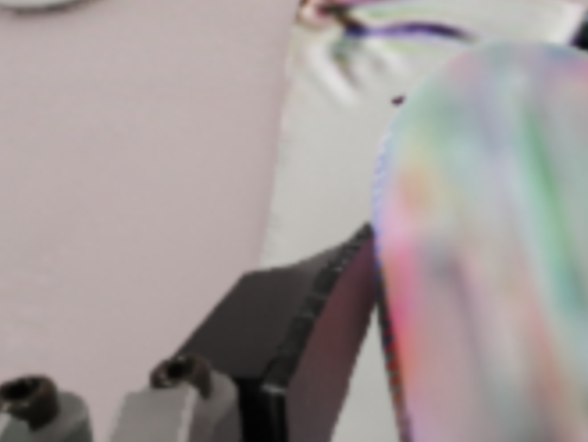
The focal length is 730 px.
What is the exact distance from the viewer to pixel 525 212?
118mm

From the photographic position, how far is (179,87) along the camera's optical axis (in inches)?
9.39

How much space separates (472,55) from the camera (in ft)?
0.425

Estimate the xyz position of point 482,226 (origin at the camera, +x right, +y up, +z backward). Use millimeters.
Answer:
(32, -1, -119)

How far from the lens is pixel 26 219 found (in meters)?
0.225

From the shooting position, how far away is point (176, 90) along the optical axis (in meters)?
0.238

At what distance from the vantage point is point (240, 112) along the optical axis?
232 mm

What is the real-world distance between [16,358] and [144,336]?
3.1 centimetres

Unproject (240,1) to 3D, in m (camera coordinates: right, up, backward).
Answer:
(-0.015, 0.074, -0.251)

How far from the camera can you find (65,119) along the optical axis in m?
0.238

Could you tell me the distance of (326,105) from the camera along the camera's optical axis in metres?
0.226

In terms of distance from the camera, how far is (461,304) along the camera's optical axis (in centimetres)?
11.5

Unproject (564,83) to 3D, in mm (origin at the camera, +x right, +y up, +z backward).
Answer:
(49, 25, -124)
